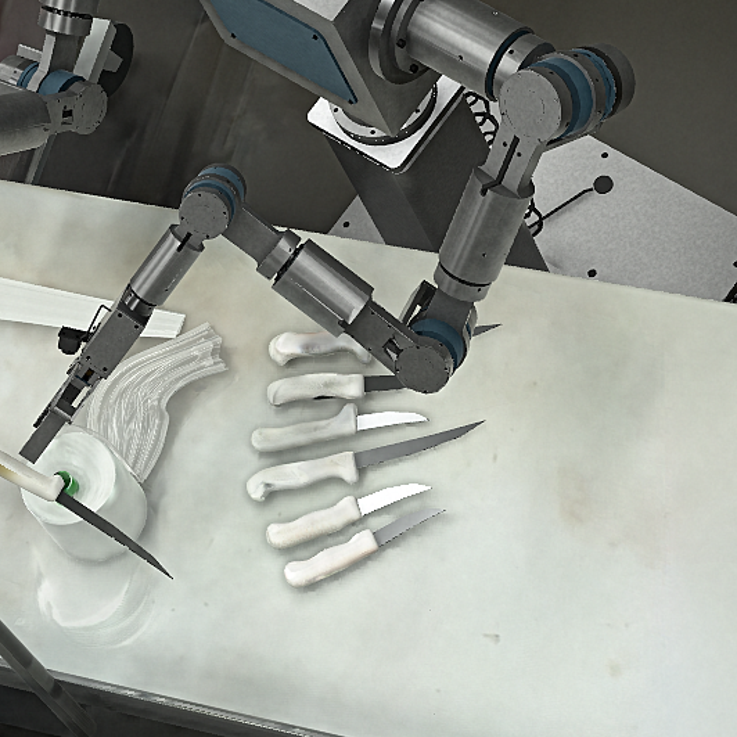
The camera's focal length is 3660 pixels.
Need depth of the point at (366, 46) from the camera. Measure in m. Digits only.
4.19
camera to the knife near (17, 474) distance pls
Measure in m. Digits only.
4.26
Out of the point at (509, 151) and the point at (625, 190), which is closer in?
point at (509, 151)
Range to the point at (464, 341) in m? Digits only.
4.22
